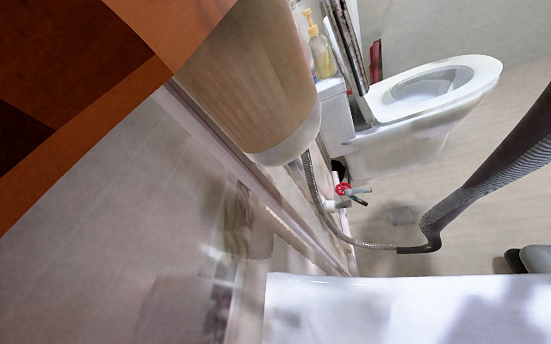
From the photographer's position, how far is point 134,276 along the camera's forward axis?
10.2cm

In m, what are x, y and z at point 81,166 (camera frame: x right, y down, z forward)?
(-0.102, -0.003, 0.094)

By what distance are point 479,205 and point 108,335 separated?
4.178ft

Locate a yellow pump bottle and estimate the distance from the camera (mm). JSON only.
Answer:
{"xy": [320, 40], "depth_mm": 645}

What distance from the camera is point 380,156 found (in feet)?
3.283

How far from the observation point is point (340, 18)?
132 millimetres

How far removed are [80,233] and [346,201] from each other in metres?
0.478

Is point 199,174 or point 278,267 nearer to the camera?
point 199,174

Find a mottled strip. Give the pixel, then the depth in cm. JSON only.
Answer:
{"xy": [340, 3], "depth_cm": 12.8}

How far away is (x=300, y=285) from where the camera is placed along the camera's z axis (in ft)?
0.667

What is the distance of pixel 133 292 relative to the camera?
0.099m

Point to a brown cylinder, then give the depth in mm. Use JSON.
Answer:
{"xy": [282, 156], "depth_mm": 105}

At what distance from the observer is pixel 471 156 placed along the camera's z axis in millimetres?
965

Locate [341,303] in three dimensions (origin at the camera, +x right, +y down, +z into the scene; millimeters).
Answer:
(72, 144, 196)

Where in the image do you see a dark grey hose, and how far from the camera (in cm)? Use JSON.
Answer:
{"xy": [532, 127], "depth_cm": 6.7}

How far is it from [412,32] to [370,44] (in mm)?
227

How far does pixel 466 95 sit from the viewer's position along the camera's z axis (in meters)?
0.709

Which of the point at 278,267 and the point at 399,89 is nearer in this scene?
the point at 278,267

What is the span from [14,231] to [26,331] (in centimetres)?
3.8

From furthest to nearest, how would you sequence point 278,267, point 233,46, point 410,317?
point 278,267 > point 410,317 > point 233,46

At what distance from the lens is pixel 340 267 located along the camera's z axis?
1.430 feet
